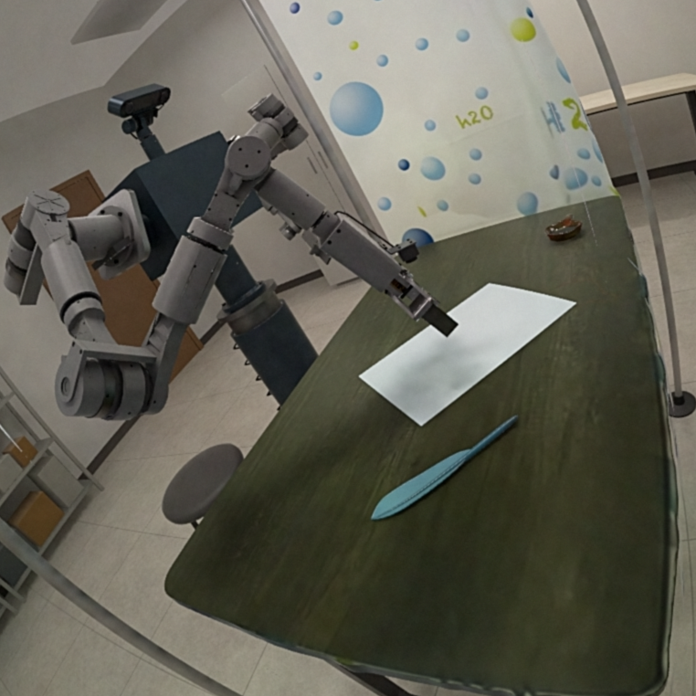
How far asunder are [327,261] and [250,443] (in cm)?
139.3

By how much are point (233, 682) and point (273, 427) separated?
3.315 feet

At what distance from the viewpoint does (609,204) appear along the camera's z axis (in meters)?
0.868

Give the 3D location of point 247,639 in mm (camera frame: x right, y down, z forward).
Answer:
(-347, 938, 1293)

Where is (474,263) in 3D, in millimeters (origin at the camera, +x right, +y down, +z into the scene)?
(258, -177, 928)

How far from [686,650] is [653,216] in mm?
1013

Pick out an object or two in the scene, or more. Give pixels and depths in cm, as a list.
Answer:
- white blank paper sheet (499, 310): 71.7 cm
- blue feather quill pen (400, 495): 48.6 cm

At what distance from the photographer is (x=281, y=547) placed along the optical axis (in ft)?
1.676

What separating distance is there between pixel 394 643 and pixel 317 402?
461 millimetres

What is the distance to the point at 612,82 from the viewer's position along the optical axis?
809 mm

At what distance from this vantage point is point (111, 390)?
0.441 metres

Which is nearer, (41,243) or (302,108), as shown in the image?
(41,243)

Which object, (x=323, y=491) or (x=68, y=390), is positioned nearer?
(x=68, y=390)

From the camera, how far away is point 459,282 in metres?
0.882

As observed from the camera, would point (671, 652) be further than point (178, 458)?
No

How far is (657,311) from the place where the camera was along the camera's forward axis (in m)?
1.617

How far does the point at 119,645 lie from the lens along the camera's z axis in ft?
4.996

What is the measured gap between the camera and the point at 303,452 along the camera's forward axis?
2.159 ft
